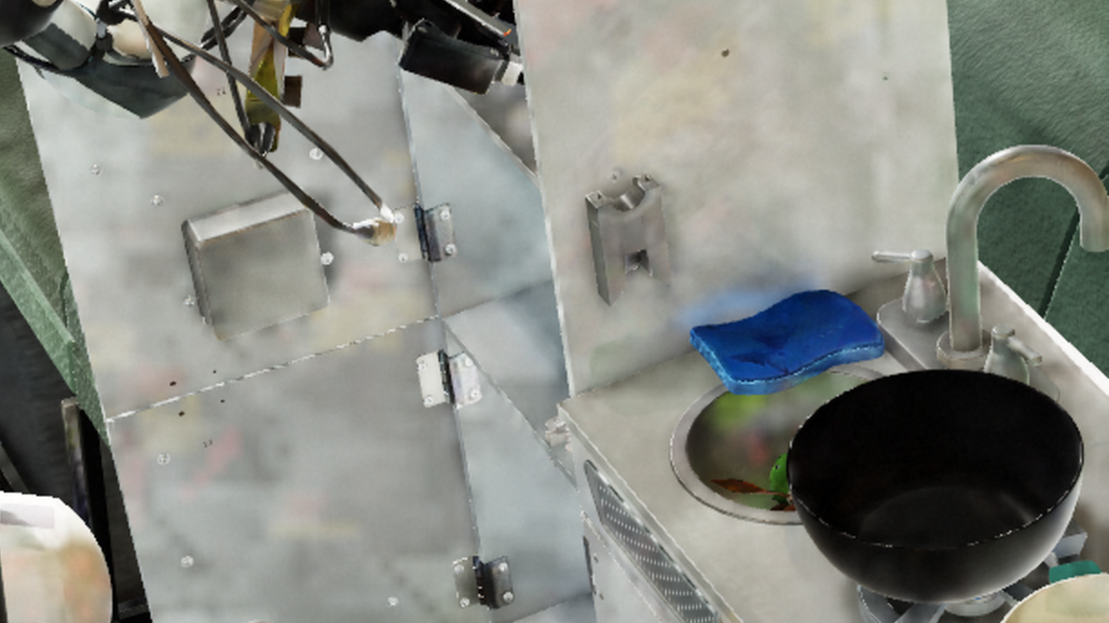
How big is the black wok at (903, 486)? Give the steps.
True span ≈ 16.7 cm
Endpoints: (788, 486), (1079, 486)
Span in pixels = 1079 − 788 = 291 px
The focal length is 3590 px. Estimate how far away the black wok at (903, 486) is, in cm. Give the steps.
Distance = focal length × true span / span in pixels = 3590 × 16.7 / 291 = 206.0 cm
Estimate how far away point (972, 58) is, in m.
2.809
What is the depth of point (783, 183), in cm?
230.0
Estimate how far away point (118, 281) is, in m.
2.473
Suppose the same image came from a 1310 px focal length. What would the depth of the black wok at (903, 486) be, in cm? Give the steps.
Distance = focal length × true span / span in pixels = 1310 × 16.7 / 291 = 75.2 cm
